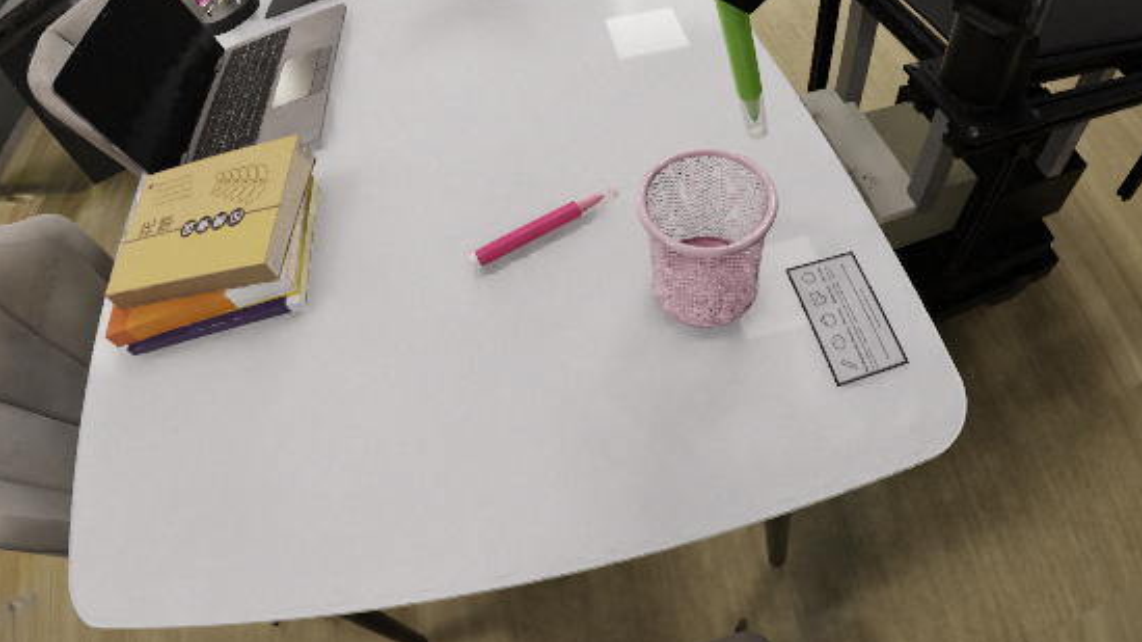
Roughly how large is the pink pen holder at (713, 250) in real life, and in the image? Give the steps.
Actual size ≈ 12.5 cm
Edge pixels: (707, 147), (707, 328)
Apparent size = 328 - 147 = 181 px
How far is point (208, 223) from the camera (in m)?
0.456
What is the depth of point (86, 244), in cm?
61.5
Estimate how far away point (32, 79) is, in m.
0.591
